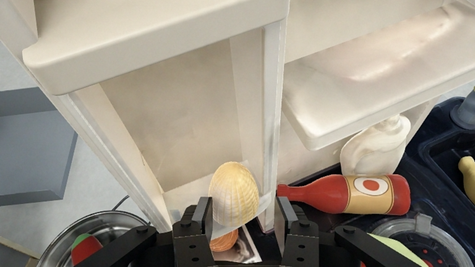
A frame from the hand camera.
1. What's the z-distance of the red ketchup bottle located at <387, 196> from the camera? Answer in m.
Around 0.260 metres.
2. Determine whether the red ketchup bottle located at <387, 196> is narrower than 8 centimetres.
Yes.
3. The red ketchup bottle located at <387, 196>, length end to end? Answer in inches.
Around 4.2 inches.
